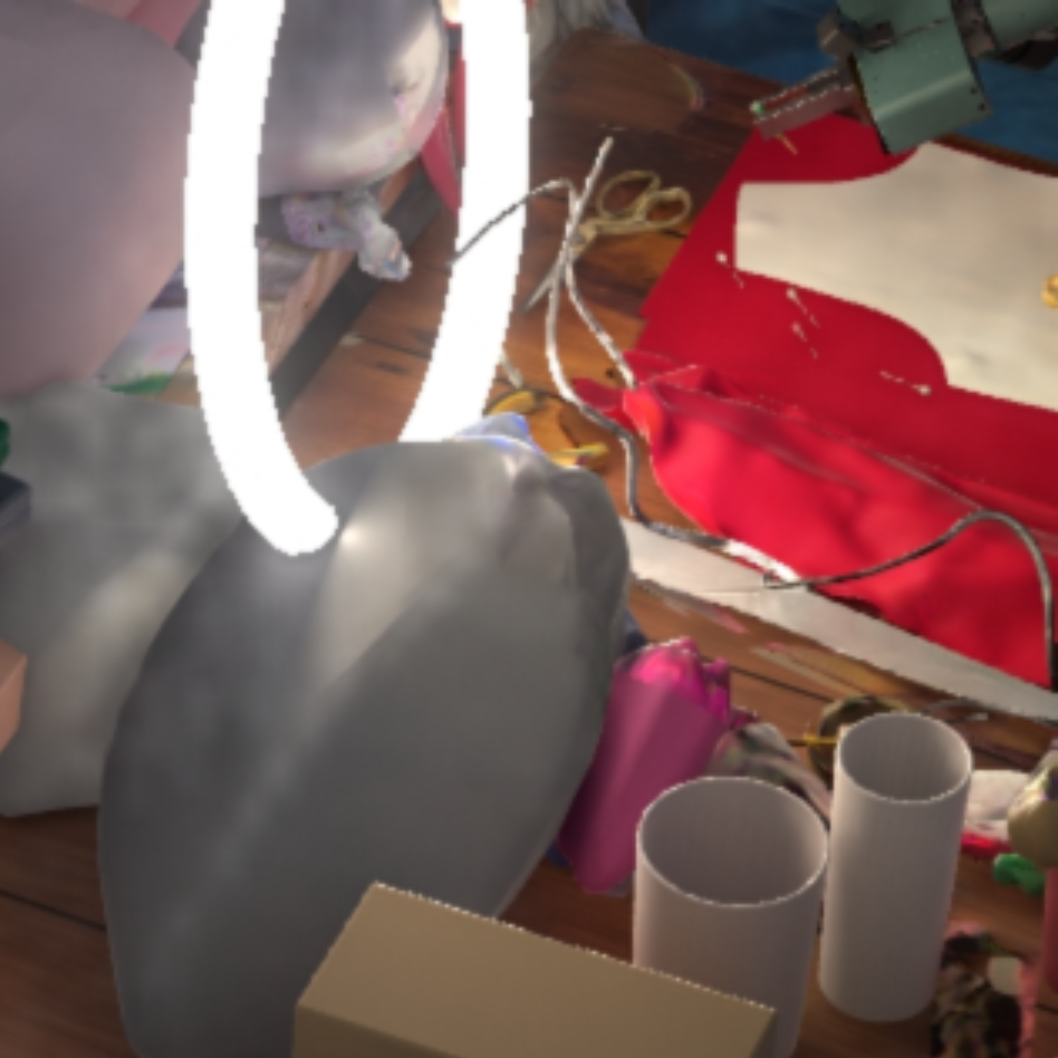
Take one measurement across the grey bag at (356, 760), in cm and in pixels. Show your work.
Actual span ≈ 27.8 cm
Opposite edges: (143, 654), (542, 853)
Span in the image = sqrt((542 - 143)^2 + (853 - 654)^2) = 446 px
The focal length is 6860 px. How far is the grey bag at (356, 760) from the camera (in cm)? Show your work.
Depth = focal length * actual span / span in the image = 6860 * 27.8 / 446 = 427.6 cm
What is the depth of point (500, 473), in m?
4.334
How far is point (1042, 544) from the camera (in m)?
4.556
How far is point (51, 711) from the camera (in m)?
4.343
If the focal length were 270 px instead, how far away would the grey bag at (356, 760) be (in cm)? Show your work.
Depth = focal length * actual span / span in the image = 270 * 27.8 / 446 = 16.8 cm
